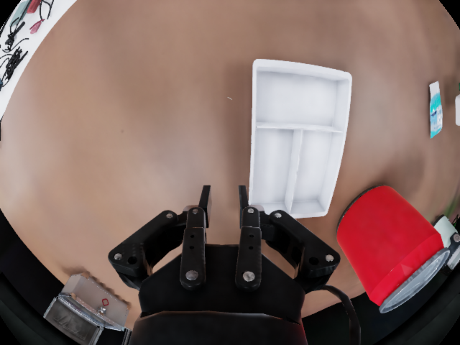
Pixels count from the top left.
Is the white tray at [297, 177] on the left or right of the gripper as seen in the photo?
right

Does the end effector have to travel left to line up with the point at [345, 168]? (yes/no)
no

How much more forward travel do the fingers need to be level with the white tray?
118 millimeters

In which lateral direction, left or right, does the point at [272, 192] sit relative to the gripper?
right

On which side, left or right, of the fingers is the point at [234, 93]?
right

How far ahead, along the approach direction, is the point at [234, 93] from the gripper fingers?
120 millimeters

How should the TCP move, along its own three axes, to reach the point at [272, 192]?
77 millimeters right; 71 millimeters down; 117 millimeters forward

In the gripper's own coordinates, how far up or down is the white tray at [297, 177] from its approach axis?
43 millimeters down

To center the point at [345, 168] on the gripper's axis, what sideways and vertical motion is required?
214 millimeters right; 26 millimeters down

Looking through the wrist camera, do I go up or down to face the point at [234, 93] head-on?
up

